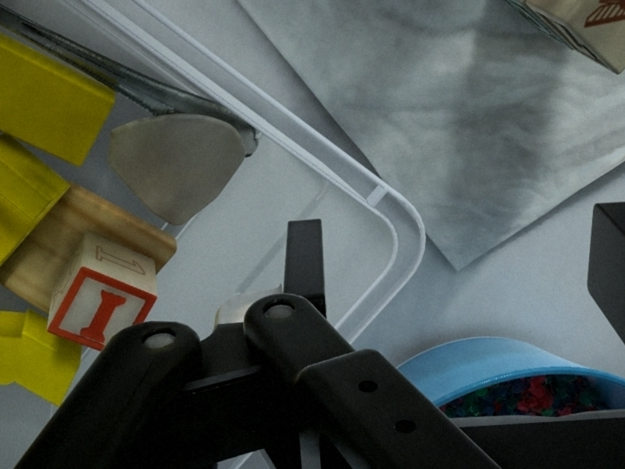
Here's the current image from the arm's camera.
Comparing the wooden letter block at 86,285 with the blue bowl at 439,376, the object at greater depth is the blue bowl.
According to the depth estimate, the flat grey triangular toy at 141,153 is 29 centimetres from the camera.
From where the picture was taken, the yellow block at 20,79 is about 27 centimetres away.
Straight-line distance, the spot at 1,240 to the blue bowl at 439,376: 18 centimetres.
